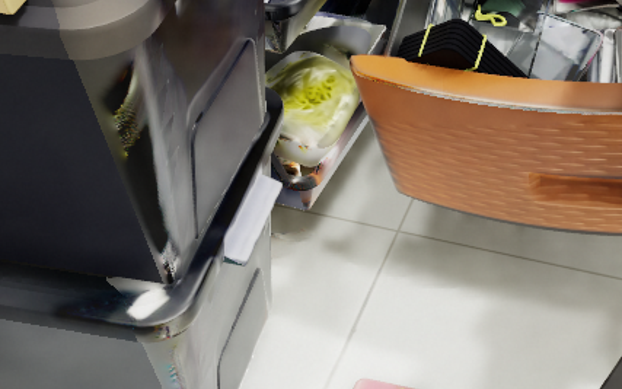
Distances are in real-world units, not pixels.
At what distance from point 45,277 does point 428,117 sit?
0.35 metres

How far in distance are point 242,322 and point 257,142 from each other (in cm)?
18.8

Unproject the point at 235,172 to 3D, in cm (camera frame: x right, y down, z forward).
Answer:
(-6.3, -1.8, 76.4)

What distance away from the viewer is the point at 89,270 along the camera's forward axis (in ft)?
2.28

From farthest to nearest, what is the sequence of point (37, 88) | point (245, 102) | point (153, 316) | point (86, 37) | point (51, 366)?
1. point (51, 366)
2. point (245, 102)
3. point (153, 316)
4. point (37, 88)
5. point (86, 37)

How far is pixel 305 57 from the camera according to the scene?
111.9 centimetres

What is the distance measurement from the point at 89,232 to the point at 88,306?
65 mm

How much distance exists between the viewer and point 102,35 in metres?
0.48

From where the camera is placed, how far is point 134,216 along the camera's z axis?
620mm

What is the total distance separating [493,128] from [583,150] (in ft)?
0.26

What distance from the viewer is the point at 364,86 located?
2.684 ft

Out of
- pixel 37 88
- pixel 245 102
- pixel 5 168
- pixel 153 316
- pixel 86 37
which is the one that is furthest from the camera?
pixel 245 102

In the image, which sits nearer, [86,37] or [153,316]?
[86,37]

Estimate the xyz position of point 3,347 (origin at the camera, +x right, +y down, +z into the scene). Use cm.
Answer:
(-26.1, 13.0, 77.7)

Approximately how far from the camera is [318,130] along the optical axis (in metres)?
1.01

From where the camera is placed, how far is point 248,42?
71.2 cm

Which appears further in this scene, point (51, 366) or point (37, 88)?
point (51, 366)

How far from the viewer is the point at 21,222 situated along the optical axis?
66.5 cm

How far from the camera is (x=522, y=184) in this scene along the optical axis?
853 mm

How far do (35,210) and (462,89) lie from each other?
1.169ft

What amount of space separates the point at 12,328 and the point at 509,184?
18.14 inches

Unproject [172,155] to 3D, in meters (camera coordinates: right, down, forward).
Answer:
(-0.092, -0.026, 0.611)

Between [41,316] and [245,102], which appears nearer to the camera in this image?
[41,316]
